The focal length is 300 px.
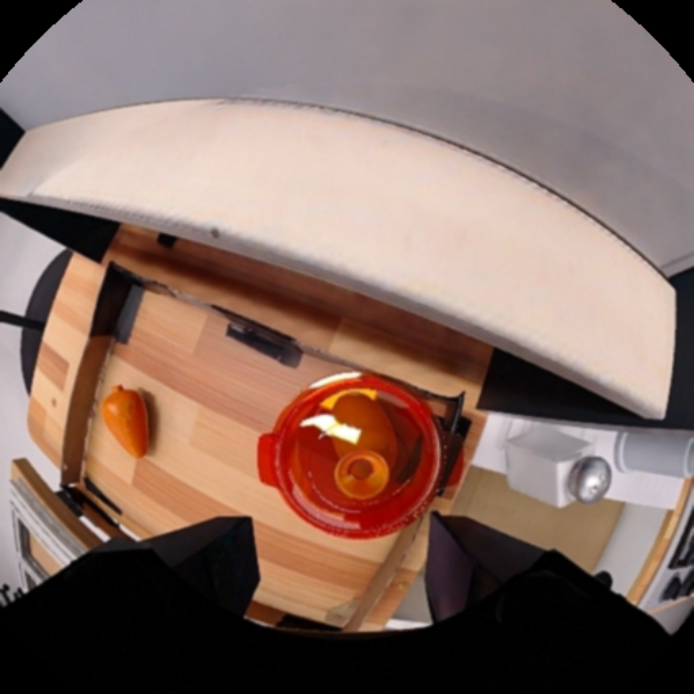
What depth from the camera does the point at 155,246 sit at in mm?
198

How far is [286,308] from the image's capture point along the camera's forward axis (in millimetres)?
189

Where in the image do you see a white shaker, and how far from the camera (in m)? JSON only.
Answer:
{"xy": [561, 460], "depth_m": 0.118}

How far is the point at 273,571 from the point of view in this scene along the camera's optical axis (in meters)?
0.165

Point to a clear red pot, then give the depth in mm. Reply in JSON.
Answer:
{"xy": [453, 469], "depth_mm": 136}

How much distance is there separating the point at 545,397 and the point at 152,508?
26.1cm

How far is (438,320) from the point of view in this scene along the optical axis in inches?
2.15

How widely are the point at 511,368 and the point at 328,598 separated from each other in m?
0.198

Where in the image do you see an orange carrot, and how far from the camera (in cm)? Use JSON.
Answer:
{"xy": [132, 411], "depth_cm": 15.6}

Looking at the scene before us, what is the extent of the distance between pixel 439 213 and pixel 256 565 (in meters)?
0.094

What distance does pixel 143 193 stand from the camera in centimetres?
5.5

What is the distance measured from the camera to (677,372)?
0.147 feet

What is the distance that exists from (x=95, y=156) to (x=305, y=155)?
0.075m

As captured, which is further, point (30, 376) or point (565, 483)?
point (30, 376)

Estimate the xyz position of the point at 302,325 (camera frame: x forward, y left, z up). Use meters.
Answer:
(0.187, 0.028, 0.013)

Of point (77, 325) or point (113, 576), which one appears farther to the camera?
point (77, 325)

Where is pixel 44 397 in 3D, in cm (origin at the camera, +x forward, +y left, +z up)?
(18.2, 29.4, -4.9)

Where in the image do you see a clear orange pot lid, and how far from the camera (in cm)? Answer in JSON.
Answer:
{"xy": [385, 453], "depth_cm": 12.3}

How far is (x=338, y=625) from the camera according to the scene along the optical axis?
158mm

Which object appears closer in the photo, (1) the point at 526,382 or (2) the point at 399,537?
(1) the point at 526,382

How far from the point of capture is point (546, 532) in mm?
251
